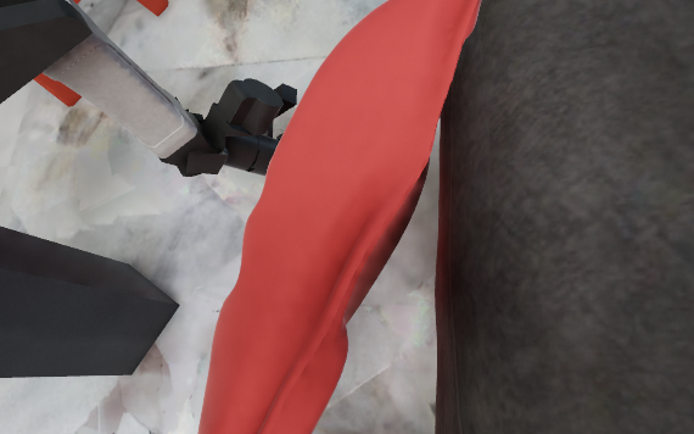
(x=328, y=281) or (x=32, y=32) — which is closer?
(x=328, y=281)

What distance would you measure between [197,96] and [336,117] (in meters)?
0.774

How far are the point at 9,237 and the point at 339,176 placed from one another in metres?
0.578

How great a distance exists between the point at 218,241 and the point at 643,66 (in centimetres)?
71.2

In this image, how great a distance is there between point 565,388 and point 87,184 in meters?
0.973

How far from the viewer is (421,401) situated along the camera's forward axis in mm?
678

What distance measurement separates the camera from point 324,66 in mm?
284

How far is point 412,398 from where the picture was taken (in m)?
0.683

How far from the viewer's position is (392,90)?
252 millimetres

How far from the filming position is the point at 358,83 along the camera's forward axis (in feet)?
0.861

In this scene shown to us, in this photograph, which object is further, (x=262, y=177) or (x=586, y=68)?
(x=262, y=177)

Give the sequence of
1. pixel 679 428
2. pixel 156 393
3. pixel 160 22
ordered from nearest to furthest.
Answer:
pixel 679 428 → pixel 156 393 → pixel 160 22

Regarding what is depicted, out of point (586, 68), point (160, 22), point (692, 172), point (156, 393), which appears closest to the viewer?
point (692, 172)

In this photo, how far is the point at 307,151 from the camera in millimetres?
268

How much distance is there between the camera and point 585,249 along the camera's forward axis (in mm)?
255

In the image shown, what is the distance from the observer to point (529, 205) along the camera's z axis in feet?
0.920

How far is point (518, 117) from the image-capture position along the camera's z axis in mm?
301

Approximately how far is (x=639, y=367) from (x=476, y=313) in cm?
9.4

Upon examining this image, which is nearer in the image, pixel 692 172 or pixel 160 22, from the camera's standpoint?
pixel 692 172

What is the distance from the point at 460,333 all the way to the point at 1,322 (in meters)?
0.536

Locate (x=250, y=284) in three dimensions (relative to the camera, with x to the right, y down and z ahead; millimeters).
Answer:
(-56, 39, 275)

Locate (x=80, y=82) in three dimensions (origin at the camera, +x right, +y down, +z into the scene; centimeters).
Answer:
(-24.0, -12.1, 43.6)

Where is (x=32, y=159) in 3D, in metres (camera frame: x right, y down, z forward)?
(-0.667, -0.122, 1.024)
